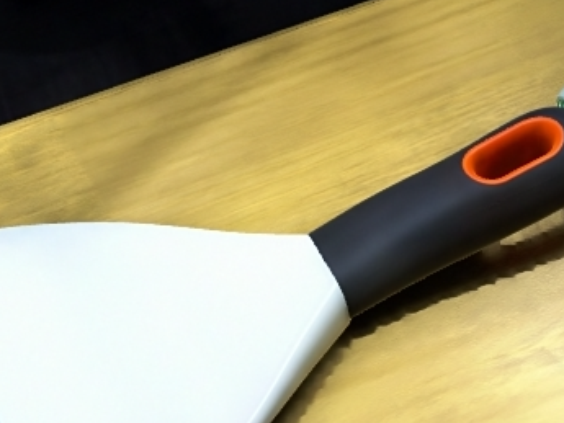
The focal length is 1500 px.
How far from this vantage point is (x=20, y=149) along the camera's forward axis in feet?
1.967

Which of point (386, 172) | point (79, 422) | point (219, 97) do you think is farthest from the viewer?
point (219, 97)

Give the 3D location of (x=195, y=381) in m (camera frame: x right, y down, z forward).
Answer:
(-0.028, 0.055, 0.488)

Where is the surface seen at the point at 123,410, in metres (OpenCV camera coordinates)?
(-0.051, 0.064, 0.481)

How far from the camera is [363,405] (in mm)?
497

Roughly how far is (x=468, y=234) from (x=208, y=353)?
3.78 inches

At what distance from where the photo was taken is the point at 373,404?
1.632ft

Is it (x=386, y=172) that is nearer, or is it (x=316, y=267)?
(x=316, y=267)

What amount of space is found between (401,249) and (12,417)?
139 mm

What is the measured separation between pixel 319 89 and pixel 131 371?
6.38 inches

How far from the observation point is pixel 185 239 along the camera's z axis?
0.530 meters

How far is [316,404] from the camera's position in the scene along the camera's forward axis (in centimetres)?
50.0

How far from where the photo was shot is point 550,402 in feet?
1.606

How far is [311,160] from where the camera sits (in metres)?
0.575

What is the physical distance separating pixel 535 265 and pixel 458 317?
3.5cm

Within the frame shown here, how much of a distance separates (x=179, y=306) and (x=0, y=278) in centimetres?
6.5

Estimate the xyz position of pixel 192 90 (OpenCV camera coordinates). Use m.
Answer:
(-0.037, -0.049, 0.610)

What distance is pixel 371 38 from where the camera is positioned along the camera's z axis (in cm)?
61.7

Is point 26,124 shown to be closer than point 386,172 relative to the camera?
No

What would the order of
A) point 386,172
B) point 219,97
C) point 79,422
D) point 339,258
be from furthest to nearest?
point 219,97, point 386,172, point 339,258, point 79,422

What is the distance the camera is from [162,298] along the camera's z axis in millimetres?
513

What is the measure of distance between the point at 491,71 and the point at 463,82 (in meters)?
0.012
